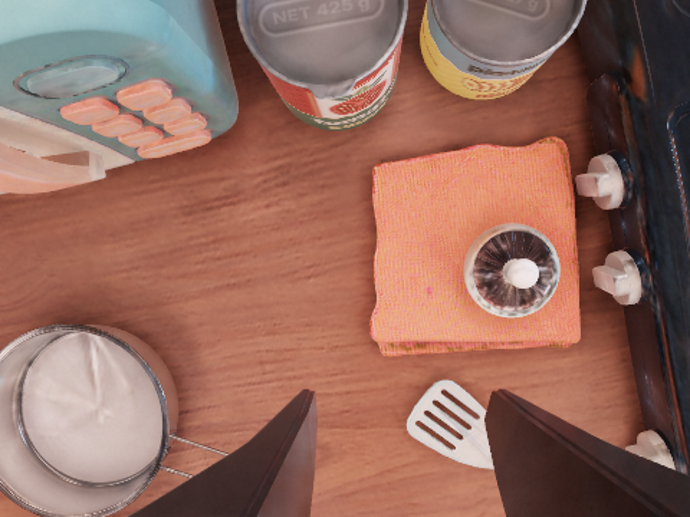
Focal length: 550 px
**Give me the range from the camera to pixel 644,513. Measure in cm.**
5.7 centimeters

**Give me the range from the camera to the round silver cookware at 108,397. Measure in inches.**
11.8 inches

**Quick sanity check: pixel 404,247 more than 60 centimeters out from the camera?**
no

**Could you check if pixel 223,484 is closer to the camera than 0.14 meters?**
yes

